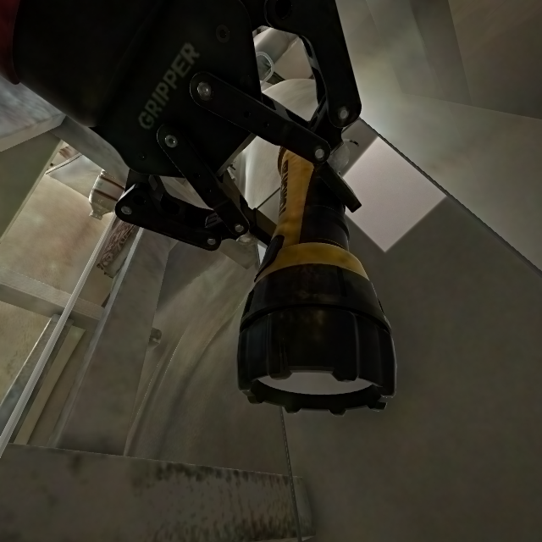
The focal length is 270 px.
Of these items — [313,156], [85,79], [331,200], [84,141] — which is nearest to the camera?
[85,79]

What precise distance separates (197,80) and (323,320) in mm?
103

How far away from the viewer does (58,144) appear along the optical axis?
9.49 inches

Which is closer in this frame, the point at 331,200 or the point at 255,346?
the point at 255,346

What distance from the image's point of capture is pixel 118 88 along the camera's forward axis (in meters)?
0.11

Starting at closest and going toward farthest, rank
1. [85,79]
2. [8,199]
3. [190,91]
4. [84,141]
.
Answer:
1. [85,79]
2. [190,91]
3. [84,141]
4. [8,199]

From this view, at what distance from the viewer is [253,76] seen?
0.362 ft

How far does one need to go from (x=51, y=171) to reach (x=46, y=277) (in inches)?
26.20

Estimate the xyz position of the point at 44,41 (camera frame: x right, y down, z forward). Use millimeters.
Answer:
(-67, -68, 79)

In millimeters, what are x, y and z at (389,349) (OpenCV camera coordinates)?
(44, 29, 98)

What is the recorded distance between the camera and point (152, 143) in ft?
0.41

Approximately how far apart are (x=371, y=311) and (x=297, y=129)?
8.6 cm

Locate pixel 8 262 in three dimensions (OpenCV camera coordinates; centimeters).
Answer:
(-47.2, -1.4, 48.2)

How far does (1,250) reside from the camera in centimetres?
48.7

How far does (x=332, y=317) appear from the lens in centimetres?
9.1

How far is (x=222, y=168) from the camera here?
0.14 m

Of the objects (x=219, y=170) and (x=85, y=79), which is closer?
(x=85, y=79)

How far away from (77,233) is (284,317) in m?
0.81

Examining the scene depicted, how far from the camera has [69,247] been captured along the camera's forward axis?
66.1 centimetres

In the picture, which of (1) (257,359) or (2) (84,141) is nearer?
(1) (257,359)

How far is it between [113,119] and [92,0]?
0.149 feet

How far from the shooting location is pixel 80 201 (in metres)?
0.82

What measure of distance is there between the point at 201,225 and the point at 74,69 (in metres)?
0.10
